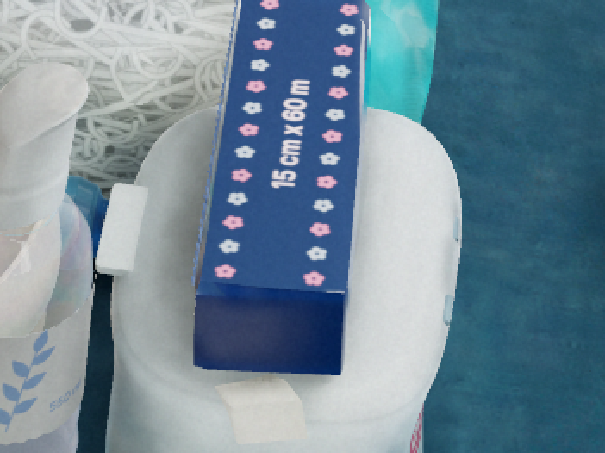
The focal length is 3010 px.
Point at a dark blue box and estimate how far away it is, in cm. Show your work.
Location: (309, 99)
Edges: (208, 176), (360, 190)
Size in pixels = √((360 − 208)² + (190 − 176)²) = 153 px
True size ≈ 5.0 cm
Distance from the camera = focal length × true size / size in pixels = 3010 × 5.0 / 153 = 98.4 cm
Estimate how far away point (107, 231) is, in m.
1.027
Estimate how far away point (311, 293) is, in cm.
94.2
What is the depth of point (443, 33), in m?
1.312
